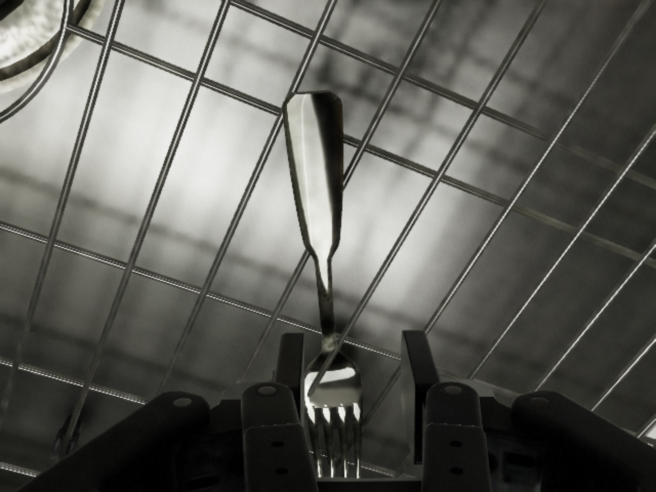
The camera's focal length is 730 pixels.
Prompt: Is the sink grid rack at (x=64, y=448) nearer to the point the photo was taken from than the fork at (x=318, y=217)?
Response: No

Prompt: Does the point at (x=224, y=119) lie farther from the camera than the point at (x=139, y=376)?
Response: No

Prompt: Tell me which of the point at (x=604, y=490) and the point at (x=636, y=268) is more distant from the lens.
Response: The point at (x=636, y=268)

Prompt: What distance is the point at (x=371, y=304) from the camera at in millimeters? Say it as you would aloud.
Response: Two hundred ninety-one millimetres

